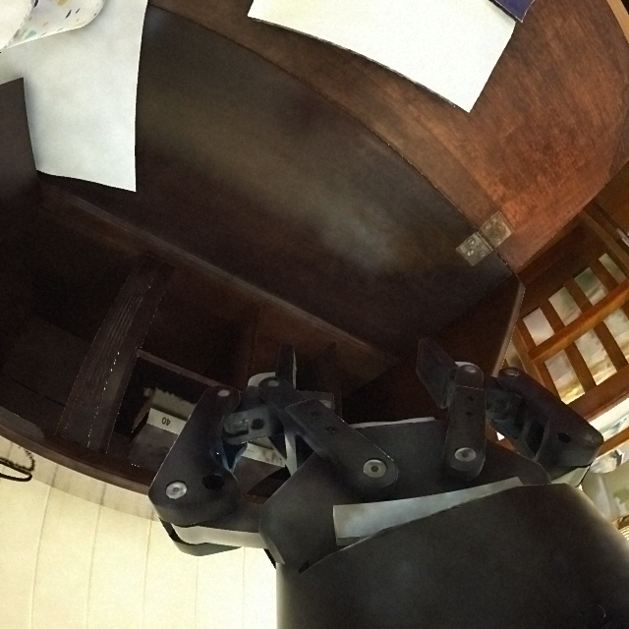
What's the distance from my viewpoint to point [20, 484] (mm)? It's 272 mm away.
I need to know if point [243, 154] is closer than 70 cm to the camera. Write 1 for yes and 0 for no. 1
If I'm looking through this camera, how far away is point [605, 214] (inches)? About 22 in.
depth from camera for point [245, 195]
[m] Maybe 0.29 m.
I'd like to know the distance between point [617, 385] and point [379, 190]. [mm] roughly 728 mm
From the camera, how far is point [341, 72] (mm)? 212 mm or so.
